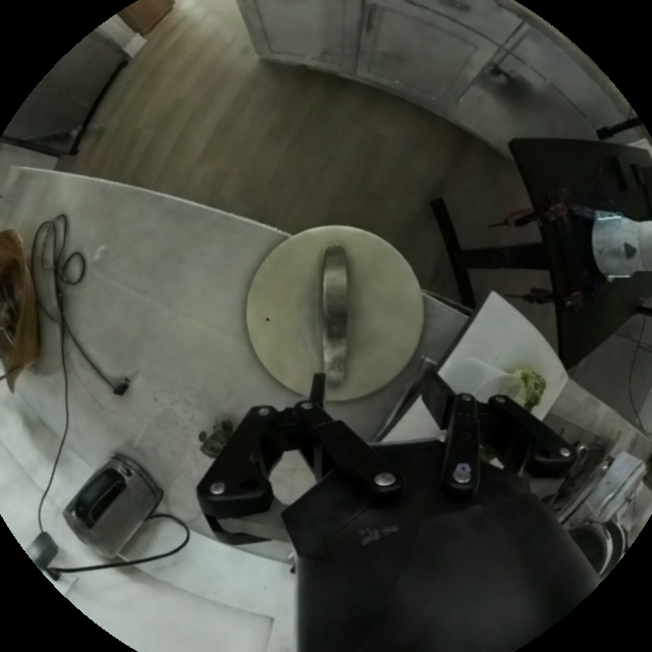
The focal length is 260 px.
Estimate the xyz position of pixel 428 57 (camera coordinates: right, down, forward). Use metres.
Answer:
(0.406, -1.065, 0.569)

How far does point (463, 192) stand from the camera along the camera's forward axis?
1098 mm

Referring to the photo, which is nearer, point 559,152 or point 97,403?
point 97,403

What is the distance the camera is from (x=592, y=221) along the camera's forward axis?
383 millimetres

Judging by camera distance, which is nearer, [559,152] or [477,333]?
[477,333]

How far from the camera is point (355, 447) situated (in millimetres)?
79

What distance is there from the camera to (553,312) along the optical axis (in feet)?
3.985

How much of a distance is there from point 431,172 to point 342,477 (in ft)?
4.624

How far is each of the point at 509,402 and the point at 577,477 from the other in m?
0.602

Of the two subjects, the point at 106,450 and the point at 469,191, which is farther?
the point at 469,191

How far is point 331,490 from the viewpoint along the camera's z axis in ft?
0.228

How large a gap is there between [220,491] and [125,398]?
1.332 ft

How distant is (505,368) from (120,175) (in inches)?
78.30

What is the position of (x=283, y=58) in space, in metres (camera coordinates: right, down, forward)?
(-0.217, -1.374, 0.810)

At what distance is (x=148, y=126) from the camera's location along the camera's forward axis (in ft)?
3.316

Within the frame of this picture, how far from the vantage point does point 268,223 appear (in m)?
1.158

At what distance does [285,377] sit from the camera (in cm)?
29.8
